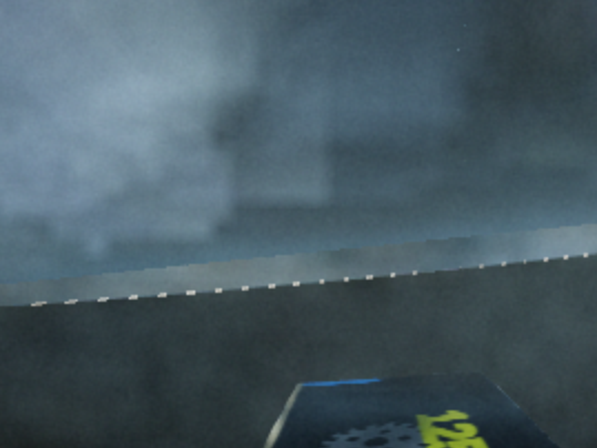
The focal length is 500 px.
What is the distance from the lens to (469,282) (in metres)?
0.33

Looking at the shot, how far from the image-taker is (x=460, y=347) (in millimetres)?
326

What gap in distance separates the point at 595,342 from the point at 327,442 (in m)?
0.26

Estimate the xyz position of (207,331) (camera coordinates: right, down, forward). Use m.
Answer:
(-0.073, 0.082, 0.385)

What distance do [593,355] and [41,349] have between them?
0.48 m

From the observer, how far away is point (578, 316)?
0.996ft

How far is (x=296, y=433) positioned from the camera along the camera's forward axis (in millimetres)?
136

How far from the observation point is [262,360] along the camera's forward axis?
1.208ft

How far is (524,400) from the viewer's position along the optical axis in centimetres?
30.7

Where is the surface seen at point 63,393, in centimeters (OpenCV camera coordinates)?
(-23.0, 15.2, 42.5)

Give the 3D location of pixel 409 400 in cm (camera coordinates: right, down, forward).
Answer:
(3.5, 5.8, 15.4)

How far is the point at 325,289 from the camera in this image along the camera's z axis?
1.183 ft

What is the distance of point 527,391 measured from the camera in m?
0.31

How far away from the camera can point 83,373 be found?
419mm
